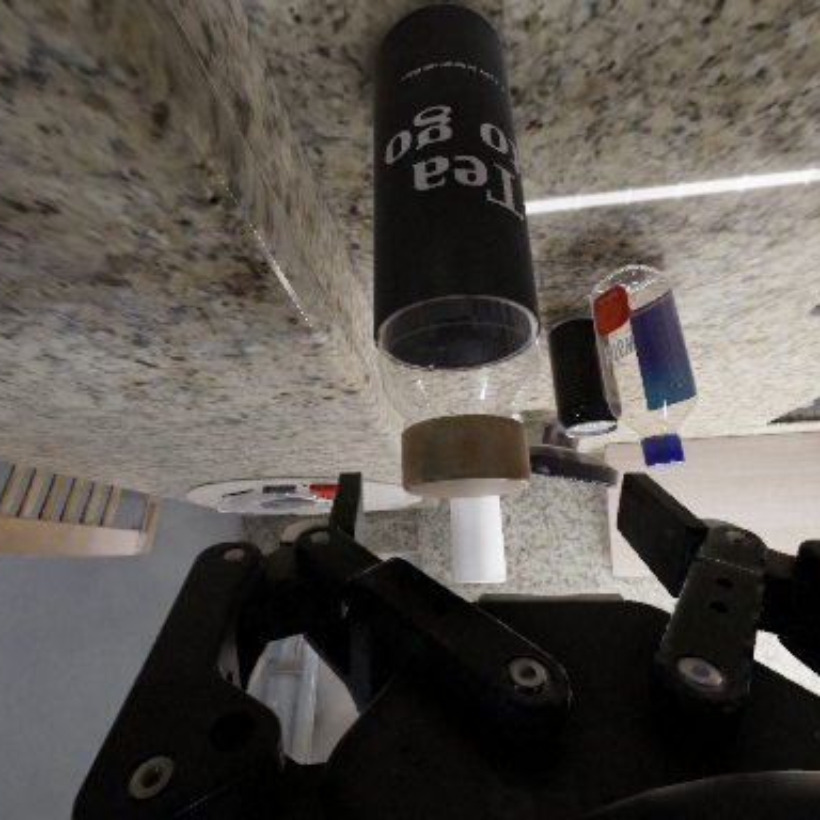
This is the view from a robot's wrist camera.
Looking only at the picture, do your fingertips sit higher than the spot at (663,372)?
no
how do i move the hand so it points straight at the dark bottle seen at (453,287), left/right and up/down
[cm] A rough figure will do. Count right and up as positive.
(-1, 7)
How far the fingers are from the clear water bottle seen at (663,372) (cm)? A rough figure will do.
28
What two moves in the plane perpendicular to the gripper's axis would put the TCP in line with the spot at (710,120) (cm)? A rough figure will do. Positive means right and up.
(16, 16)
